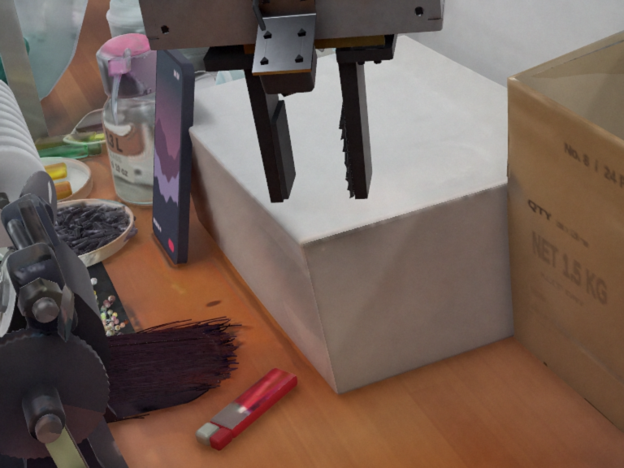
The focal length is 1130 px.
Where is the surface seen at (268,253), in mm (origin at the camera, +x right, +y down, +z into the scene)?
(-29, 13, 751)

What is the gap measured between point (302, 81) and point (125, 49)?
0.46m

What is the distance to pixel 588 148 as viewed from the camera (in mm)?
599

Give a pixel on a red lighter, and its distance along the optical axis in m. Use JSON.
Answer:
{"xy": [265, 400], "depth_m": 0.712}

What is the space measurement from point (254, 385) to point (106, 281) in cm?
21.7

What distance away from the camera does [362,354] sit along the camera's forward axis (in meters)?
0.71

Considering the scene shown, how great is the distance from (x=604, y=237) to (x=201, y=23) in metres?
0.24

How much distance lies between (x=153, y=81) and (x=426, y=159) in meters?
0.32

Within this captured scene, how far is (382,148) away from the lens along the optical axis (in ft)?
2.53

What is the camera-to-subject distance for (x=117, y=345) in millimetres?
768

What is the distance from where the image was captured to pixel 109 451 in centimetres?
68.6

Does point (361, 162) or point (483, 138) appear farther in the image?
point (483, 138)

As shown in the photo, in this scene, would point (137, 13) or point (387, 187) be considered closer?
point (387, 187)

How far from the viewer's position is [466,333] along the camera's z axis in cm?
73.5

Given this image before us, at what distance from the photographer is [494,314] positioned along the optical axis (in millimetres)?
737

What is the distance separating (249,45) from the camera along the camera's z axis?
547mm

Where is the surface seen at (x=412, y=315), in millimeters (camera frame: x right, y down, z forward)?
(63, 51, 714)

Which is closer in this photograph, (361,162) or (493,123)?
(361,162)

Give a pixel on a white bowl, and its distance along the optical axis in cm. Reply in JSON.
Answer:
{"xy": [98, 253], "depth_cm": 91.6}

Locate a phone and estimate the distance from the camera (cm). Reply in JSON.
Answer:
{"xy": [178, 195], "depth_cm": 87.7}
